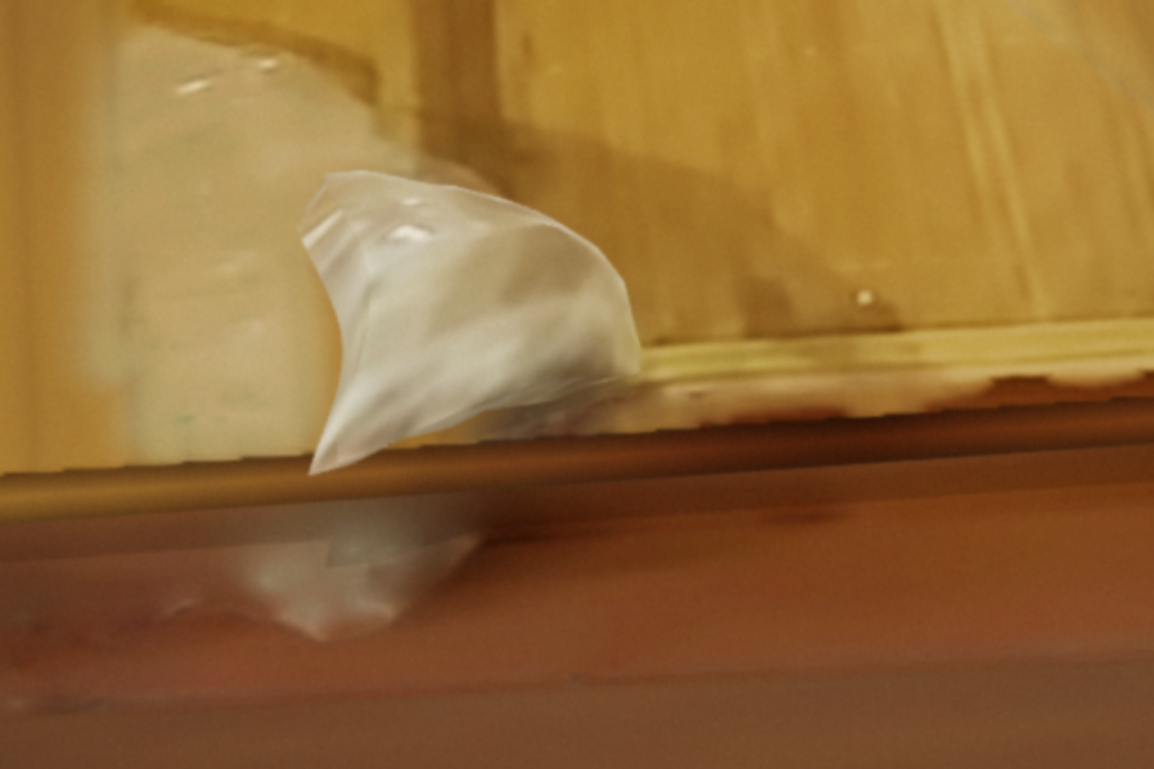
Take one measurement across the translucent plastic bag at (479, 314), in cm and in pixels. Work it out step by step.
Actual size ≈ 6.8 cm
Edge pixels: (339, 322), (630, 306)
Apparent size = √((630 − 339)² + (322 − 306)²) = 291 px
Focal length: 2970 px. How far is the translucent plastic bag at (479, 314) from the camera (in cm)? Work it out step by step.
Distance = focal length × actual size ÷ apparent size = 2970 × 6.8 ÷ 291 = 69.4 cm
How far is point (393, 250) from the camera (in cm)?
69.4
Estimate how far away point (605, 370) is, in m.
0.688
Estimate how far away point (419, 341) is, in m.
0.680
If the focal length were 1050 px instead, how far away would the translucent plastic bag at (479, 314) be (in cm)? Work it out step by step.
Distance = focal length × actual size ÷ apparent size = 1050 × 6.8 ÷ 291 = 24.5 cm
